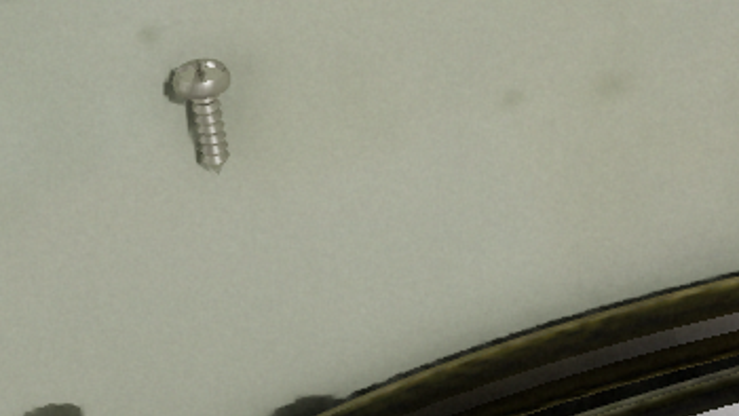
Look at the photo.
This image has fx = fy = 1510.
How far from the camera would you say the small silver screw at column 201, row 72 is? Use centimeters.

approx. 17.4 centimeters

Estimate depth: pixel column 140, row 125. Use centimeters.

approx. 18.1 centimeters

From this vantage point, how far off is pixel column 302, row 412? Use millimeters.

approx. 201 millimeters

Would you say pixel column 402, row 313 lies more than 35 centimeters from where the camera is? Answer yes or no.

no

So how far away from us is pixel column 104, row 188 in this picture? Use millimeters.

approx. 184 millimeters

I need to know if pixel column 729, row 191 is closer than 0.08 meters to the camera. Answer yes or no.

no

